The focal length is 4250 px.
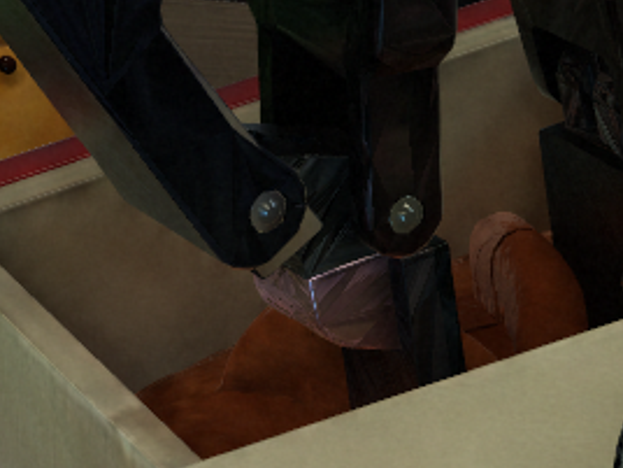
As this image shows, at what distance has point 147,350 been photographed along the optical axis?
0.594m

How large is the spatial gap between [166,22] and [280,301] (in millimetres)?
247

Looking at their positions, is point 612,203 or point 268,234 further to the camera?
point 612,203

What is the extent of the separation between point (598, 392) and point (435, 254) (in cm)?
3.6

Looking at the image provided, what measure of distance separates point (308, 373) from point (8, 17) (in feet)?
0.259

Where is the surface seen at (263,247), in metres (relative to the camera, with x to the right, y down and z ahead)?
(-0.006, 0.002, 0.515)

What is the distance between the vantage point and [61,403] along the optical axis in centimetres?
53.9

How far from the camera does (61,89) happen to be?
51.2 centimetres

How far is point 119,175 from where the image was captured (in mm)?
525

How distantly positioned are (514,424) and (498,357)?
67 millimetres

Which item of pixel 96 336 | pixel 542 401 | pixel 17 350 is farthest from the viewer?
pixel 96 336

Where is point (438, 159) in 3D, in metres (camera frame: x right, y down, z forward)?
(0.016, -0.009, 0.524)

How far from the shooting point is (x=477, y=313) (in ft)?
1.899

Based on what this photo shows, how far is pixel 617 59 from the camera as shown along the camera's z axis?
535 mm

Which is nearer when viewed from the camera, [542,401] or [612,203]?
[542,401]

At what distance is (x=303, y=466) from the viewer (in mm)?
494

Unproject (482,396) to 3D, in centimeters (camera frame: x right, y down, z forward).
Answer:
(2.0, 1.9, 50.5)

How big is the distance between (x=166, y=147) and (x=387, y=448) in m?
0.044

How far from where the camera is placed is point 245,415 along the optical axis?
0.565 metres

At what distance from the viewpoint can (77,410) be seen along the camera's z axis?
0.534 metres

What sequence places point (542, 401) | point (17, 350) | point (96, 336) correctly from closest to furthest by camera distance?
point (542, 401), point (17, 350), point (96, 336)

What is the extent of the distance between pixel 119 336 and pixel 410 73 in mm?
89
